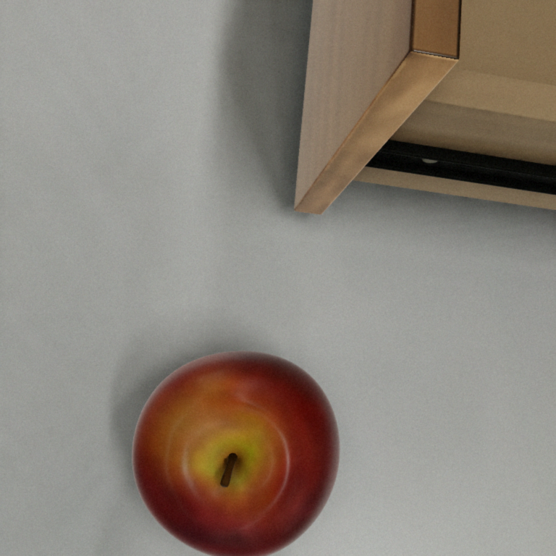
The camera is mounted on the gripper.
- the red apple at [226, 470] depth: 240 millimetres
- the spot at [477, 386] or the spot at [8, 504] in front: the spot at [8, 504]
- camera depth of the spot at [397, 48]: 186 millimetres
